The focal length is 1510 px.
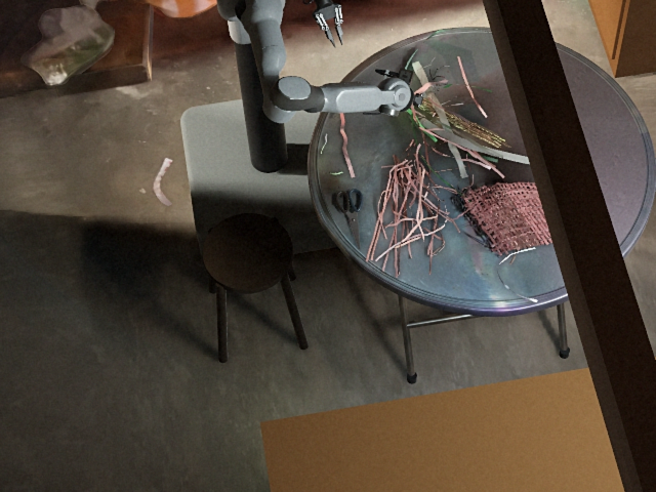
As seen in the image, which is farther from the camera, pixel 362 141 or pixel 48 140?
pixel 48 140

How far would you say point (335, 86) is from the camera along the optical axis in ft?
13.61

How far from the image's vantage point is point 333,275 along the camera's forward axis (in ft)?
17.47

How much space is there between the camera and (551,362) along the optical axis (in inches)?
201.14

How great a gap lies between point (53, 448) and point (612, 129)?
2.10 meters

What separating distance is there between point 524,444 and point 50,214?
7.476 feet

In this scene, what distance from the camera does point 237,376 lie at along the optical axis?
16.818 ft

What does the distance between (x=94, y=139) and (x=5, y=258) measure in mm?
589

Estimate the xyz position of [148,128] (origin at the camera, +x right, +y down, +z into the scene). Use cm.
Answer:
(-67.9, -44.3, 569.7)

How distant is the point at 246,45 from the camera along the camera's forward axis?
15.283 ft

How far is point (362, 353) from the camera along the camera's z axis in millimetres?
5155

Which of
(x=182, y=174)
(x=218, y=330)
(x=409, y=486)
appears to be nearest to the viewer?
(x=409, y=486)

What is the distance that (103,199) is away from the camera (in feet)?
18.15

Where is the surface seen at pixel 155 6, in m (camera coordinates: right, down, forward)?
(-0.677, -0.938, 5.909)

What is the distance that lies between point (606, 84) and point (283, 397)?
148.3 centimetres

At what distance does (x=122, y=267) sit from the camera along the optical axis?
17.637 ft

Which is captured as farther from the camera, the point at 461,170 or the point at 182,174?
the point at 182,174

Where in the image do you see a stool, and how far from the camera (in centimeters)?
[246, 256], 485.7 centimeters
